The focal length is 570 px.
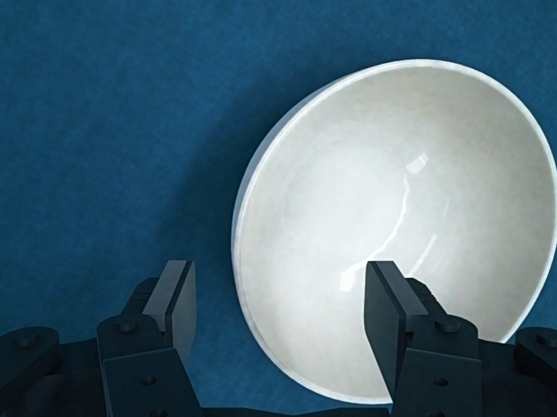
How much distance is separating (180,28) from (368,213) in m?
0.107

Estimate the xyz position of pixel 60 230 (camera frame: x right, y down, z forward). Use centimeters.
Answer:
(-8.2, 0.8, 21.5)

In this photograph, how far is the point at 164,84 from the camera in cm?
21.2

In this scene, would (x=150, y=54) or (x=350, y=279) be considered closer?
(x=150, y=54)

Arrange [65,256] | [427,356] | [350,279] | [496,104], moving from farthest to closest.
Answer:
1. [350,279]
2. [65,256]
3. [496,104]
4. [427,356]

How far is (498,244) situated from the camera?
0.228m

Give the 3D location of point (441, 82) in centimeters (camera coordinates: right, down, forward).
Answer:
(5.6, -4.3, 19.7)

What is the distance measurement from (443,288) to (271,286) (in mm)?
73

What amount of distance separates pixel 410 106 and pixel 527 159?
46 millimetres

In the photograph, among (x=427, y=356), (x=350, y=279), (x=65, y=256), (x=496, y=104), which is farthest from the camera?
(x=350, y=279)

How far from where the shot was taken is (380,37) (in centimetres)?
23.2

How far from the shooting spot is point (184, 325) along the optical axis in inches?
5.61

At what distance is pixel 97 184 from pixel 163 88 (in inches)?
1.73

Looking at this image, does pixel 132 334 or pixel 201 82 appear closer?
pixel 132 334

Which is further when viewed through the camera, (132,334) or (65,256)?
(65,256)

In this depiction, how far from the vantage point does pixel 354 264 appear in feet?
0.813

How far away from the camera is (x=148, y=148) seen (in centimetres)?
21.6

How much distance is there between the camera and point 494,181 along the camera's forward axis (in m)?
0.225

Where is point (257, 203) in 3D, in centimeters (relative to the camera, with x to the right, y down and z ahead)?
(-0.8, -0.2, 21.9)

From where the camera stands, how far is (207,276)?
0.775 ft

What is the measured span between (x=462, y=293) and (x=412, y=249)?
2.8cm

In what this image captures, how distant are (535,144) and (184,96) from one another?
12.7cm

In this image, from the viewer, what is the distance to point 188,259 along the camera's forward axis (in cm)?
23.2
